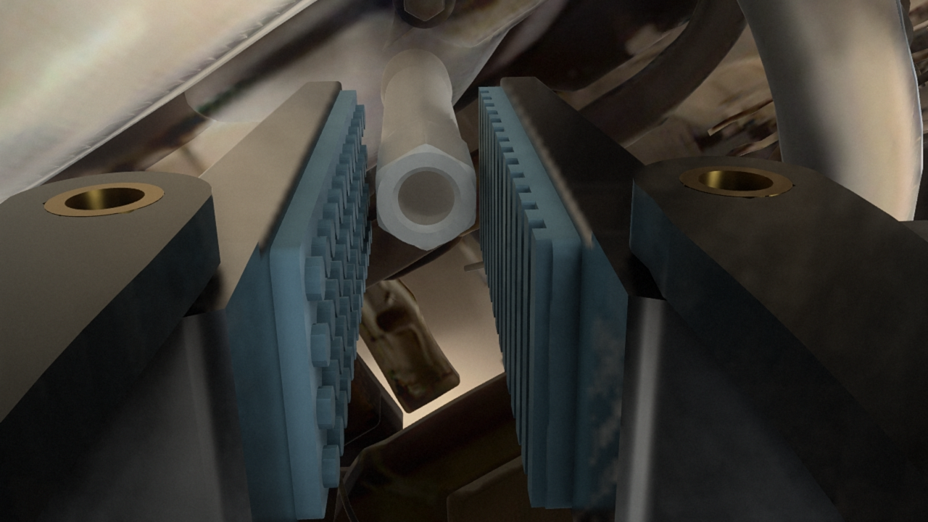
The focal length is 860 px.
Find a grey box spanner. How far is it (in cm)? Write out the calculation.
Pixel: (437, 164)
Edge pixels: (378, 149), (468, 149)
Span in the image = 468 - 378 = 90 px
Real span ≈ 1.1 cm
Distance from the camera = focal length · real span / span in the image = 860 · 1.1 / 90 = 10.5 cm
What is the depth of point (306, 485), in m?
0.06
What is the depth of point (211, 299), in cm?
4.5
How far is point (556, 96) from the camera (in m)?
0.10
